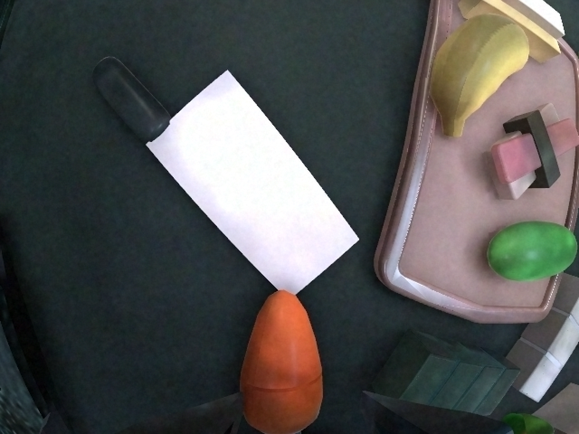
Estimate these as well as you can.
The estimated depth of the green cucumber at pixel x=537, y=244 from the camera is 108 millimeters.
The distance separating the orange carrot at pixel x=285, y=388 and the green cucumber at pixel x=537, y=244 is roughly 143 millimeters.
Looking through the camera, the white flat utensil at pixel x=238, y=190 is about 129 millimeters away.
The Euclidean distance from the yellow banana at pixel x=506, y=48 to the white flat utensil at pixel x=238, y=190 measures 148 millimeters.
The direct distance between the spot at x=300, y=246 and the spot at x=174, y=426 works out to 94 millimeters.
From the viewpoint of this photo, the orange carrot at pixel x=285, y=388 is 110 millimeters away.
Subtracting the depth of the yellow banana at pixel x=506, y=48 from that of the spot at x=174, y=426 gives -28 millimeters.
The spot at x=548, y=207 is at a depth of 135 millimeters.
